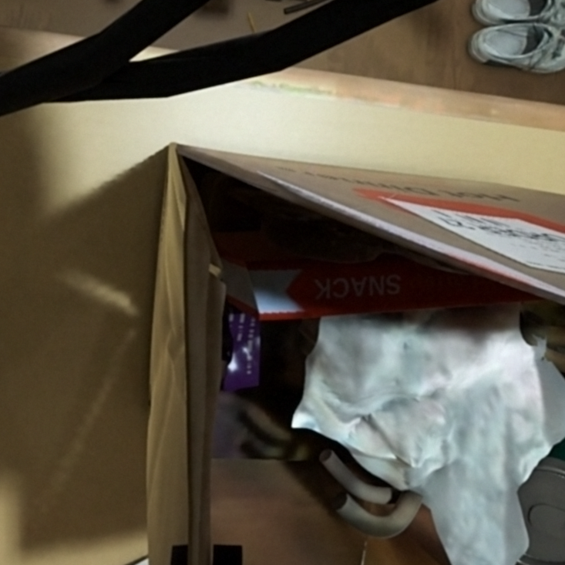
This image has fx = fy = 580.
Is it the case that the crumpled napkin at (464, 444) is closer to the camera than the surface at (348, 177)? Yes
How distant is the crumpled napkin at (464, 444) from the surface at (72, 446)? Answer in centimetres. Around 32 centimetres
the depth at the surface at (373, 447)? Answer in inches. Around 11 inches
